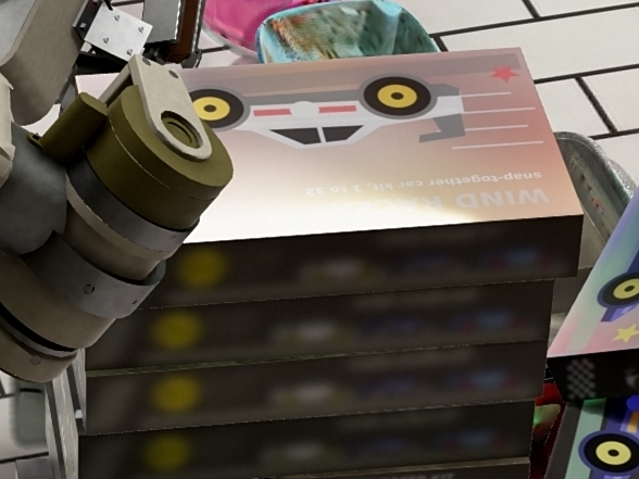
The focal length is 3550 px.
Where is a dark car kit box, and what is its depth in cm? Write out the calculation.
Pixel: (346, 373)
Edge pixels: (77, 392), (544, 382)
Span in the image = sqrt((544 - 77)^2 + (392 - 382)^2) = 467 px
Physical span: about 25.1 cm
Depth = focal length * physical span / span in the image = 3550 * 25.1 / 467 = 190.8 cm
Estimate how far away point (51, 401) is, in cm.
200.9
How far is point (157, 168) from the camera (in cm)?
161.4
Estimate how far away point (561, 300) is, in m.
2.19
